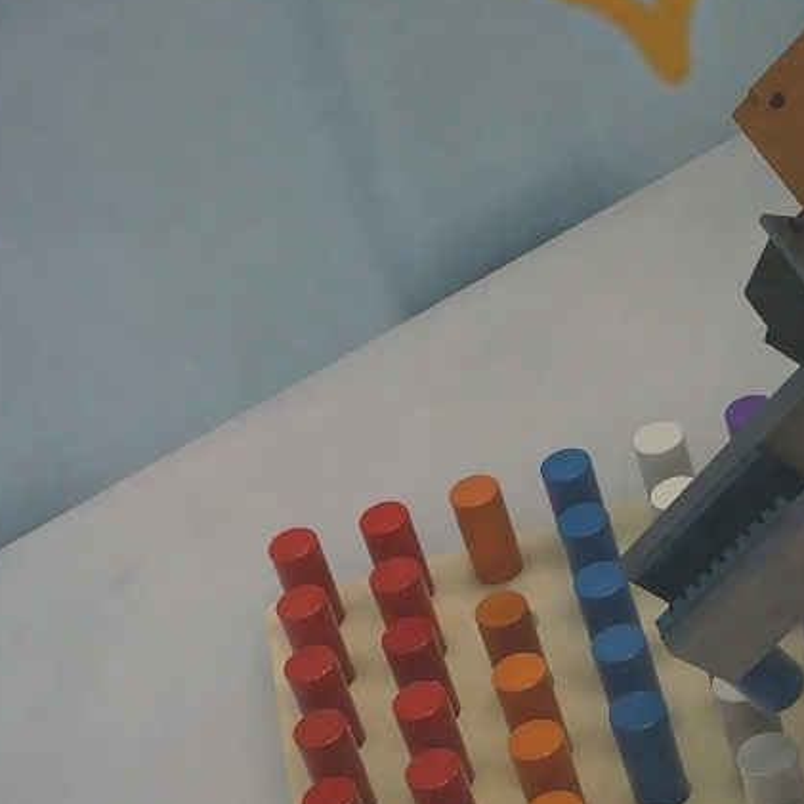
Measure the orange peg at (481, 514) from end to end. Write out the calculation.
True span ~ 3.1 cm
Edges: (469, 477), (504, 582)
Apparent span = sqrt((504 - 469)**2 + (582 - 477)**2) = 111 px
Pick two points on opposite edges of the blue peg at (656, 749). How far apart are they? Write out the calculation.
True span ~ 1.5 cm
Edges: (620, 760), (677, 743)
Apparent span = sqrt((677 - 620)**2 + (760 - 743)**2) = 59 px
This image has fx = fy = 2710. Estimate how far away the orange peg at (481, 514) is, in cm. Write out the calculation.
Depth = focal length * true span / apparent span = 2710 * 3.1 / 111 = 75.7 cm
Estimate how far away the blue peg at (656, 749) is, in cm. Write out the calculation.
Depth = focal length * true span / apparent span = 2710 * 1.5 / 59 = 68.9 cm
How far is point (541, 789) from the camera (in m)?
0.66
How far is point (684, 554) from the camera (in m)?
0.60
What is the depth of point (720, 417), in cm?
81.8
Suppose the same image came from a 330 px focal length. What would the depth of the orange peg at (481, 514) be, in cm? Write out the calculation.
Depth = focal length * true span / apparent span = 330 * 3.1 / 111 = 9.2 cm
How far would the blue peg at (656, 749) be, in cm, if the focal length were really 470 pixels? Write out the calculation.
Depth = focal length * true span / apparent span = 470 * 1.5 / 59 = 11.9 cm
